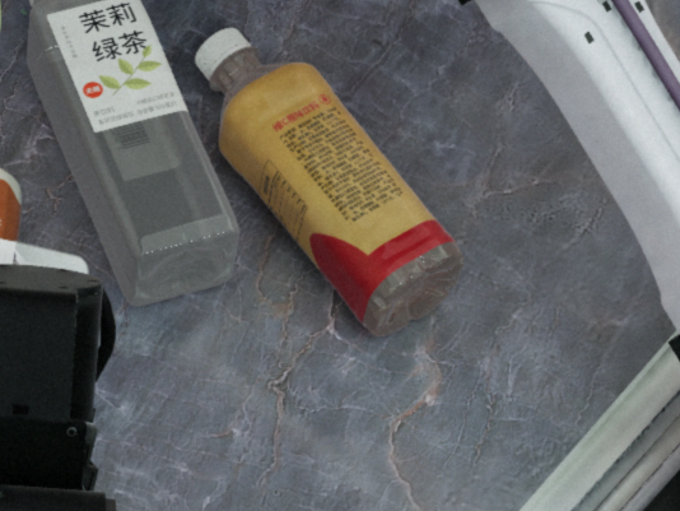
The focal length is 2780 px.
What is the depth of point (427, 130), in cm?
154.2
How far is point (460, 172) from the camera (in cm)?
153.2
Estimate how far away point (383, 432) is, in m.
1.45
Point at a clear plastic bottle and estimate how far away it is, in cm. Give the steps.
Pixel: (120, 184)
Edge pixels: (66, 159), (186, 108)
Span in the image = √((186 - 66)² + (159 - 108)²) = 130 px
True span ≈ 7.3 cm
Depth = focal length × true span / span in the image = 2780 × 7.3 / 130 = 156.1 cm
